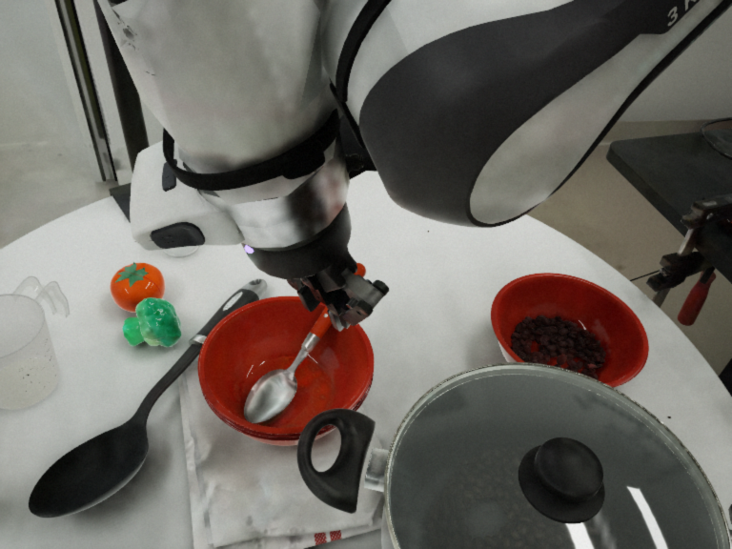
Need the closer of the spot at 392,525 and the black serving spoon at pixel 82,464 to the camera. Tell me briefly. The spot at 392,525, I think.
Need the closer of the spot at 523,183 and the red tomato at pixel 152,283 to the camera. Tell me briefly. The spot at 523,183, I think.
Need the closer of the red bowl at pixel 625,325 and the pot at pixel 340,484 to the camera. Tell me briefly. The pot, I think.
